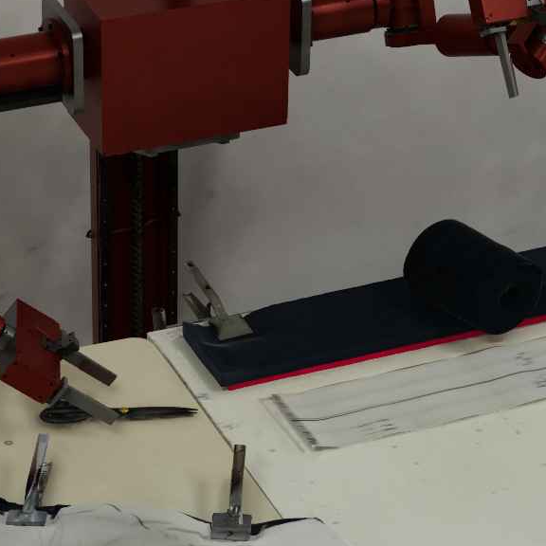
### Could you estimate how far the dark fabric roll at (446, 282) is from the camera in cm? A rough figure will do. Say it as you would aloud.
Four hundred thirteen centimetres

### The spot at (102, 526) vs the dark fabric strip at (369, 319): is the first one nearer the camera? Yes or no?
Yes

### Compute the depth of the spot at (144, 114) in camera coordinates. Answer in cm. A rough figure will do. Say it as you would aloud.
Four hundred twenty centimetres

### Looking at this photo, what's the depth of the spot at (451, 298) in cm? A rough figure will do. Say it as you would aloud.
Four hundred thirteen centimetres

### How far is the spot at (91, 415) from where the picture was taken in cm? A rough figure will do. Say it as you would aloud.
Three hundred ninety-eight centimetres

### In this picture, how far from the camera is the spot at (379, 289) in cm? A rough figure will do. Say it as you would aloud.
Four hundred twenty-eight centimetres

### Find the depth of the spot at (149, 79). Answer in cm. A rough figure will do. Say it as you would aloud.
Four hundred seventeen centimetres

